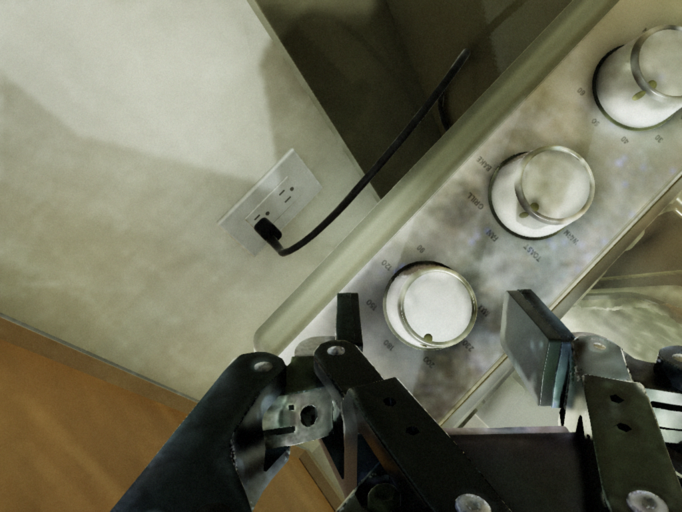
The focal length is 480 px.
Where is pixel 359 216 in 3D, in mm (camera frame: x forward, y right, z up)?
(590, 23, 49)

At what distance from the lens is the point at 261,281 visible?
54.8cm

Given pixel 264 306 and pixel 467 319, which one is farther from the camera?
pixel 264 306

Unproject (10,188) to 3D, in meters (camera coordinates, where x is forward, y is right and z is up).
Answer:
(0.359, -0.247, 0.051)

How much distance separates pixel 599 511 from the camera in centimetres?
7.3

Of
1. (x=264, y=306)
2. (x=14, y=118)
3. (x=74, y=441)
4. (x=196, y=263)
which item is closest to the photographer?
(x=14, y=118)

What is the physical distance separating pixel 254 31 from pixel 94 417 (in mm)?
360

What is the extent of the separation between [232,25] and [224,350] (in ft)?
1.149

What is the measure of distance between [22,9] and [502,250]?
33.8 centimetres

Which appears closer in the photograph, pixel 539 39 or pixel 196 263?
pixel 539 39

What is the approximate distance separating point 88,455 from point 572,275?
36.7cm

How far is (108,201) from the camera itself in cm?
40.5

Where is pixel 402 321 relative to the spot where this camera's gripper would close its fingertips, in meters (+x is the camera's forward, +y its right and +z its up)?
(0.012, -0.007, -0.005)

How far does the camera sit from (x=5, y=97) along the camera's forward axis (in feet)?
1.084

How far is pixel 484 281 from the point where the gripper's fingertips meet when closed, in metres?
0.047

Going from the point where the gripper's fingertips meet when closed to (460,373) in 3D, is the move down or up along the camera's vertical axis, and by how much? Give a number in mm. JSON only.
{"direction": "down", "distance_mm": 30}

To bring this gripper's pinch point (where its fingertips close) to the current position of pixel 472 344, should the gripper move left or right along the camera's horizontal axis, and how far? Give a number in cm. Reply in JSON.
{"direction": "right", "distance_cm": 2.5}

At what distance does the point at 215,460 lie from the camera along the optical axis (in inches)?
3.35

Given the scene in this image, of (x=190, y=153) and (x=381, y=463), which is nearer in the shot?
(x=381, y=463)

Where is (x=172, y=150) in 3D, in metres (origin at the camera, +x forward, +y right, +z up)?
(0.416, -0.146, 0.092)

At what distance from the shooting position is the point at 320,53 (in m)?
0.429

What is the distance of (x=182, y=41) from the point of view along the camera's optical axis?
0.378 m

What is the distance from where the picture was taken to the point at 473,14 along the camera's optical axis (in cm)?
36.8

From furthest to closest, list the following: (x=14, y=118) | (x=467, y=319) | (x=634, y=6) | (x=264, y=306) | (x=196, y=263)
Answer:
(x=264, y=306)
(x=196, y=263)
(x=14, y=118)
(x=634, y=6)
(x=467, y=319)

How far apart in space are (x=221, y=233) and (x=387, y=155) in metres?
0.209

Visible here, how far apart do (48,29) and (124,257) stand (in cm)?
19.2

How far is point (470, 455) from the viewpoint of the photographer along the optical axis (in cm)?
8.9
